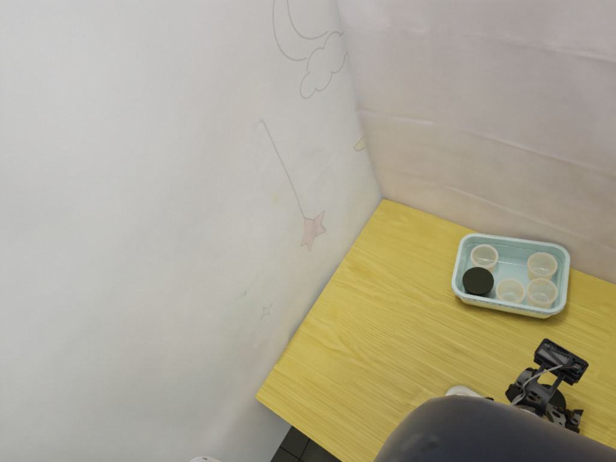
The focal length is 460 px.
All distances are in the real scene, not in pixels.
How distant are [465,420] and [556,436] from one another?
1.40 inches

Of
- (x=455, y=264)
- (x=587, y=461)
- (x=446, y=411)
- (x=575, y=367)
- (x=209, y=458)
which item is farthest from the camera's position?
(x=455, y=264)

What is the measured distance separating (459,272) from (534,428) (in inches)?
34.27

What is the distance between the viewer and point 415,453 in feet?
0.556

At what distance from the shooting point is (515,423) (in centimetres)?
18.5

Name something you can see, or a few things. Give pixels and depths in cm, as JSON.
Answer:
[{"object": "clear sample jar", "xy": [541, 293], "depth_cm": 93.6}]

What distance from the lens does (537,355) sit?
706 mm

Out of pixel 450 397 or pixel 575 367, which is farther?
pixel 575 367

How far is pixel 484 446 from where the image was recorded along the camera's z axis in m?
0.165

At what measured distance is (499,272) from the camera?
104.1 cm

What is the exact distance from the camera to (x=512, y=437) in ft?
0.570

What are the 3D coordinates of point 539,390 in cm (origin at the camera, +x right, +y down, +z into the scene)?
(34.3, 23.5, 68.1)

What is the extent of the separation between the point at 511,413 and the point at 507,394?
0.651 m

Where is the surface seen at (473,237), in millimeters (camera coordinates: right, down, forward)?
(371, 15, 1029)

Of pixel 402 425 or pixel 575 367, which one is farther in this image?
pixel 575 367

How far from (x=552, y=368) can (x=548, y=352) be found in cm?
3.6

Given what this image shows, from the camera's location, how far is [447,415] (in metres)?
0.193

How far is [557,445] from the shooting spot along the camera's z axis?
174 mm
